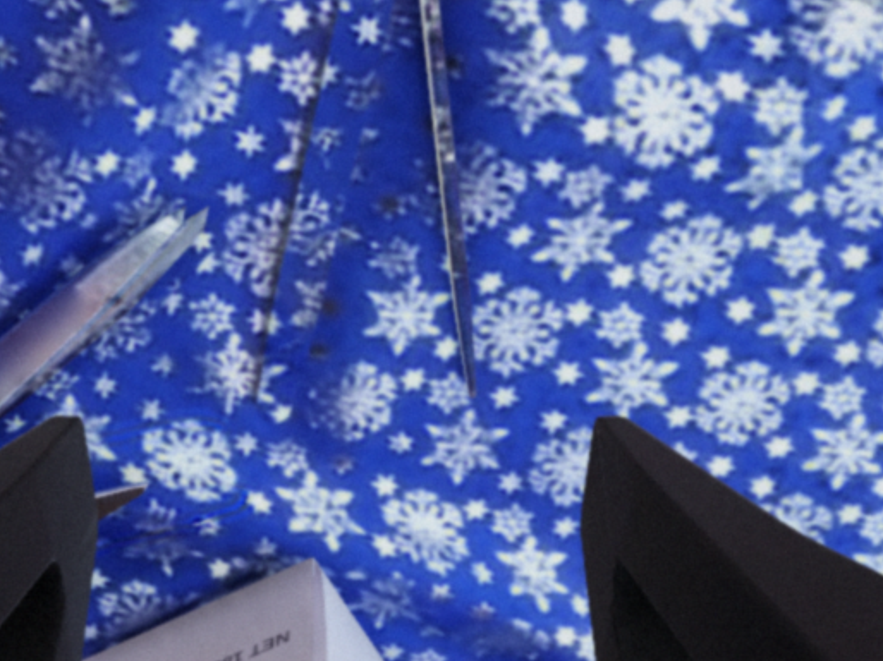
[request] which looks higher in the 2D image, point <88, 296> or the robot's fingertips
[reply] Point <88, 296>.
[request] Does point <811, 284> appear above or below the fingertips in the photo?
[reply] Above.
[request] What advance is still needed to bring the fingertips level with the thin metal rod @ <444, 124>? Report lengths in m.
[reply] 0.190 m.
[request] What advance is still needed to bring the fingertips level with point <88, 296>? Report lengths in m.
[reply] 0.182 m.
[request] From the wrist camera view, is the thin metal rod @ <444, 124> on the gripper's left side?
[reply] No.
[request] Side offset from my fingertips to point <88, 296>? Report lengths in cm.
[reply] Left by 6.8 cm.
